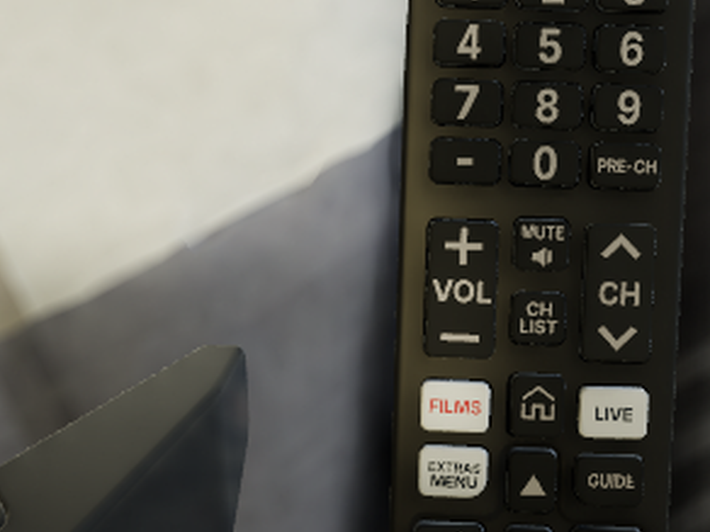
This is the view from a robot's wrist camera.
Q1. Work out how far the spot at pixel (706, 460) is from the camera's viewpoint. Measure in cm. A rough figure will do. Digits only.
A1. 16

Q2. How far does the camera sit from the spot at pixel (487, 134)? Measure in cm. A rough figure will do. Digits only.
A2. 15

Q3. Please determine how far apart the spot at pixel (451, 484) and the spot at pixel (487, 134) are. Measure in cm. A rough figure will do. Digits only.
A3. 5

